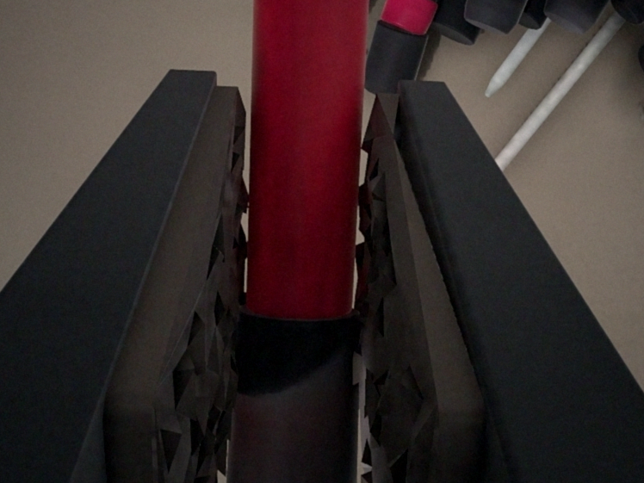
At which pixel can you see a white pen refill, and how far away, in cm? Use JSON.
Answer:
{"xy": [503, 164], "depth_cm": 18.7}

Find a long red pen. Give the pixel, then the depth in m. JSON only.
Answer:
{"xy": [294, 63], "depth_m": 0.073}

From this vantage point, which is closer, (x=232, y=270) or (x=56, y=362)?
(x=56, y=362)

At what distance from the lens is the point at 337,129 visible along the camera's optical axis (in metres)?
0.074

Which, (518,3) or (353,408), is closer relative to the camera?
(353,408)

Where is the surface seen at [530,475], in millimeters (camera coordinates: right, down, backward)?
(8, 8, -32)

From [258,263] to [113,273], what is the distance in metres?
0.033

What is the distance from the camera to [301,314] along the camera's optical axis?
0.075 m

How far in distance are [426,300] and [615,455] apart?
0.044 feet

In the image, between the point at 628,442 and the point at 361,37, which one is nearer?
the point at 628,442

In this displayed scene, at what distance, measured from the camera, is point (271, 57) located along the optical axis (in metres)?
0.074

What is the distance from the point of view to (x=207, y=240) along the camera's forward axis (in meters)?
0.052

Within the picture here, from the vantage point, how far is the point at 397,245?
5.3cm

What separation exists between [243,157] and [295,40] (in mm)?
11

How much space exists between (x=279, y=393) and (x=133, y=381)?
38 millimetres

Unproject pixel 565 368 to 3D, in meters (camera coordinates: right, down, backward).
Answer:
(0.010, 0.005, -0.038)

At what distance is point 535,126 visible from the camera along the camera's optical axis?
18.6 centimetres

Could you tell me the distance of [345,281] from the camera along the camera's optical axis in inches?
3.03

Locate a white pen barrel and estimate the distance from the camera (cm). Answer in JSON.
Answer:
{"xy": [485, 0], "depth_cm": 16.9}

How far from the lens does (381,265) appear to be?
5.8 centimetres
